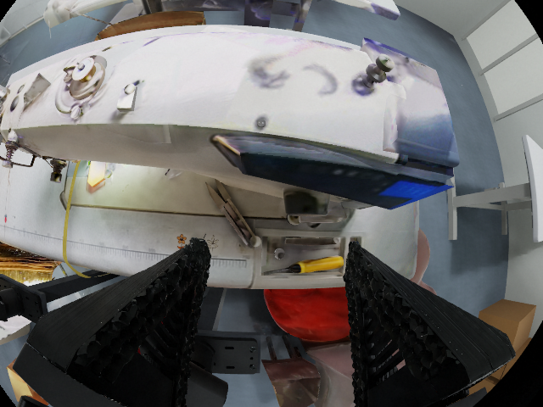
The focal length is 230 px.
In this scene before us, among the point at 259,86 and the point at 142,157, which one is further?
the point at 142,157

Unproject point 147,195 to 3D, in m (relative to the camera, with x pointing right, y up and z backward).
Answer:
(-0.199, 0.013, -0.322)

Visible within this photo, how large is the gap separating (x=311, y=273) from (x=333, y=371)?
752 millimetres

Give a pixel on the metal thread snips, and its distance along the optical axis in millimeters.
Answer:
(231, 206), 335 millimeters

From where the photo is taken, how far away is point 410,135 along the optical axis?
5.57 inches

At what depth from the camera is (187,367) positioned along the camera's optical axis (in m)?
0.070

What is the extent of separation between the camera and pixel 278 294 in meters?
0.760

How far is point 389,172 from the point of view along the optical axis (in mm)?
165

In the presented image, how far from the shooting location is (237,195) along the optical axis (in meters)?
0.341

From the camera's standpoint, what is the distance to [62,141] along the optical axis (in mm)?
128

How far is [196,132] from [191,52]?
0.207 ft

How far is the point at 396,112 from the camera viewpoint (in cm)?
14.2

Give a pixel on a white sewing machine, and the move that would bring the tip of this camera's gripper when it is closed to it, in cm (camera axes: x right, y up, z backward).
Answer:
(167, 102), offset (-7.1, 8.9, -2.7)

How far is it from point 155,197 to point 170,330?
0.298m

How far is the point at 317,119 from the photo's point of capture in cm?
14.0

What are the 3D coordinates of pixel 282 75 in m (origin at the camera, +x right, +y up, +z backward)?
(0.007, 0.086, -0.134)

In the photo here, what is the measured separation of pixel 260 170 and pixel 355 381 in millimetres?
145

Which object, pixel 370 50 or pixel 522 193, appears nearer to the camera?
pixel 370 50

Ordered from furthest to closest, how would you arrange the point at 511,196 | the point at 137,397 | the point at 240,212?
the point at 511,196 → the point at 240,212 → the point at 137,397
